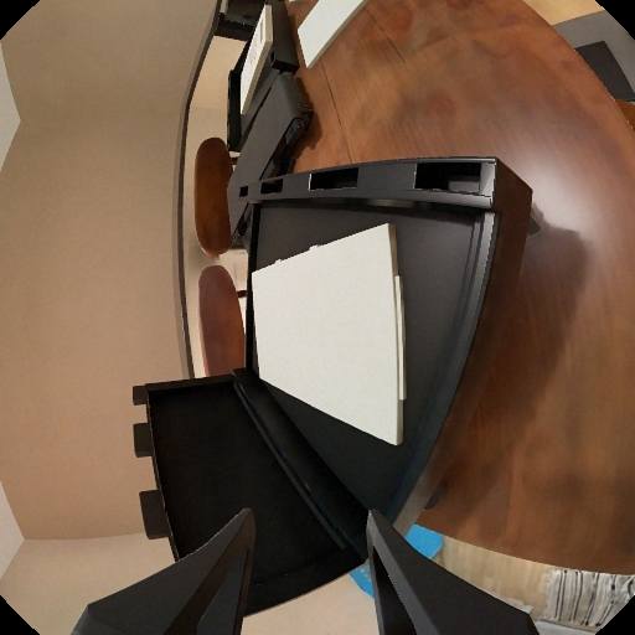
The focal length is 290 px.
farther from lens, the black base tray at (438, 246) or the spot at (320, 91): spot at (320, 91)
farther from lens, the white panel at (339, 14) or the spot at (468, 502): white panel at (339, 14)
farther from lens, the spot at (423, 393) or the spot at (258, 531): spot at (258, 531)
